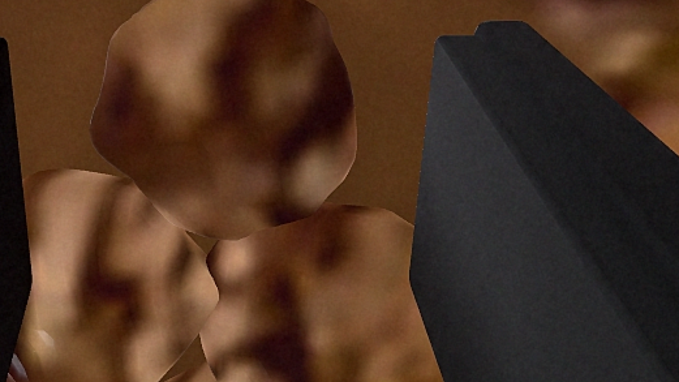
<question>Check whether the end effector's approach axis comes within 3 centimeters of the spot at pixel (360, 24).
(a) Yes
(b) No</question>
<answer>(a)</answer>
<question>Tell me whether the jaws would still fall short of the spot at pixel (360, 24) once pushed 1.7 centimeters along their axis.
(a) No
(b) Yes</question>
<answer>(b)</answer>
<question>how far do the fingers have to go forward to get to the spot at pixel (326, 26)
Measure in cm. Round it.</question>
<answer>3 centimeters</answer>
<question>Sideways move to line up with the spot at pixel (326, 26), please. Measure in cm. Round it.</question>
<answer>1 centimeter to the right</answer>
